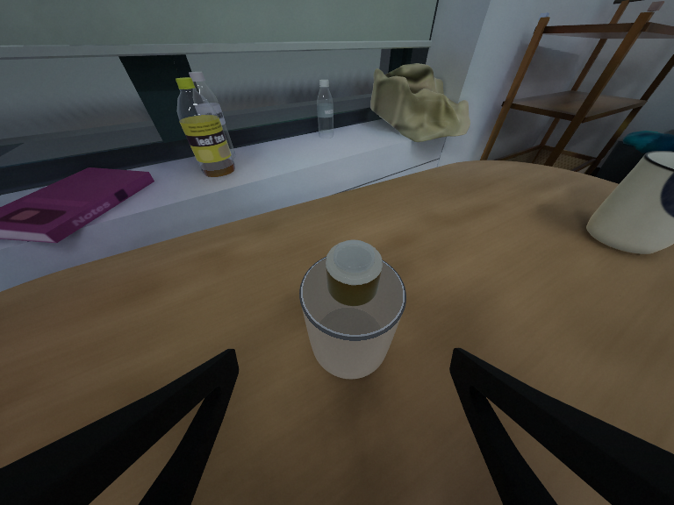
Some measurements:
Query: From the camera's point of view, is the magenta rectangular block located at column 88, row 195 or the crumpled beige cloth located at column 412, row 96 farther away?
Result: crumpled beige cloth
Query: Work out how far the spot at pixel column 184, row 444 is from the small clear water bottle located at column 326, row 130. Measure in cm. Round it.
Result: 87
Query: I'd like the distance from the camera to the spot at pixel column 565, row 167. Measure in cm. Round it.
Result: 127
